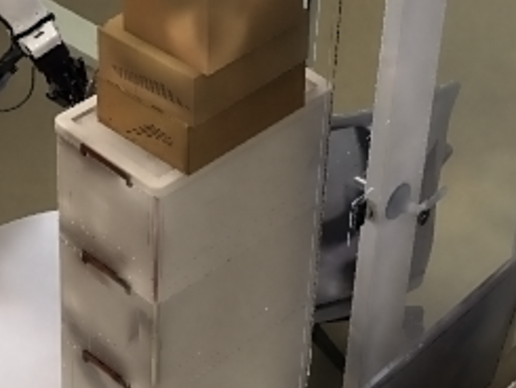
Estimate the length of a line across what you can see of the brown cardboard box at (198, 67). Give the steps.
Real size: about 36.4 cm
Endpoints: (99, 70), (294, 66)
Size in the image = sqrt((294 - 99)^2 + (70 - 66)^2) = 195 px
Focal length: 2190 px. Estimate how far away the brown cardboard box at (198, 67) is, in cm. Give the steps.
Depth = focal length * real size / size in the image = 2190 * 36.4 / 195 = 408.8 cm
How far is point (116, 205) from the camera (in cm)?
409.7
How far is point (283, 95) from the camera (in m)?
4.113
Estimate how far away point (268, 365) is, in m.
4.609
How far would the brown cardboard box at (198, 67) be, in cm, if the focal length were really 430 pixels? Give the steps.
Depth = focal length * real size / size in the image = 430 * 36.4 / 195 = 80.3 cm
